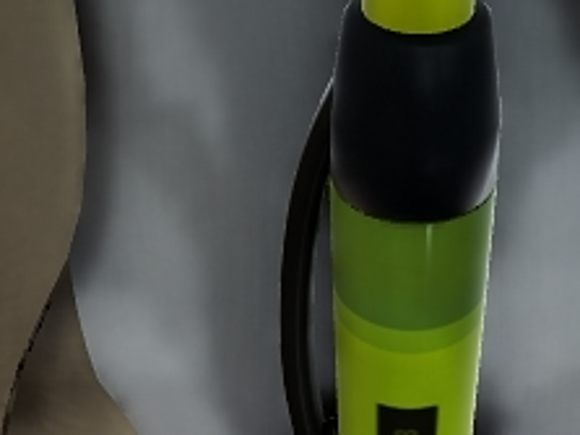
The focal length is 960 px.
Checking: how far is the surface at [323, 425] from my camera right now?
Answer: ~3.7 inches
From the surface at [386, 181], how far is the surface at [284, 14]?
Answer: ~0.9 inches
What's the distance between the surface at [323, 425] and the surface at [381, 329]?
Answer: ~0.8 inches
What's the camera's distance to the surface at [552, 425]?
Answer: ~4.4 inches
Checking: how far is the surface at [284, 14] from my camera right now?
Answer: ~3.2 inches
